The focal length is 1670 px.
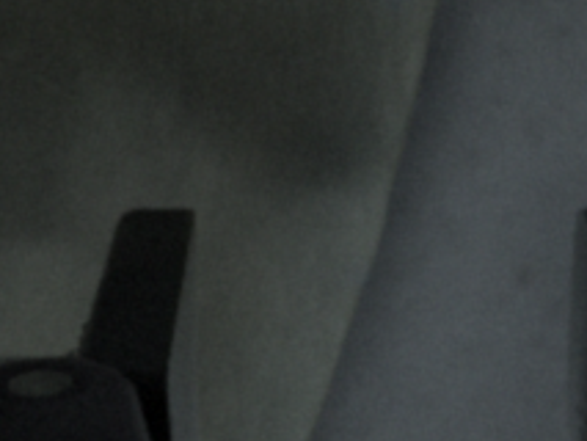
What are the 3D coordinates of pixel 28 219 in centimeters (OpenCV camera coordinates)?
(-2.6, 0.0, 16.7)

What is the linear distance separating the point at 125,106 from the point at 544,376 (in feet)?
0.198

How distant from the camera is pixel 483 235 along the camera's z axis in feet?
0.604

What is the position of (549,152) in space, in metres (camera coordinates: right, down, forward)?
(0.028, -0.007, 0.181)

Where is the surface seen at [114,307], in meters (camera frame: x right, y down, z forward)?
(-0.013, 0.006, 0.122)

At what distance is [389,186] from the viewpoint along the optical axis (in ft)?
0.582

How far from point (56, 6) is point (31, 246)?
0.026m

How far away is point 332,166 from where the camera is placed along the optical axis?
6.78 inches

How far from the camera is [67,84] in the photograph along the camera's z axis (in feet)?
0.523

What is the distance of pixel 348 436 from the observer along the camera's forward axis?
193 millimetres

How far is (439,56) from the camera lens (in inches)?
6.98

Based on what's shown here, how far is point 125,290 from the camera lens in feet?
0.412

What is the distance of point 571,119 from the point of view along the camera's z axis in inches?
7.07

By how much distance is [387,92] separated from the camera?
17.2 centimetres

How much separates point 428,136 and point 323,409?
0.034 m
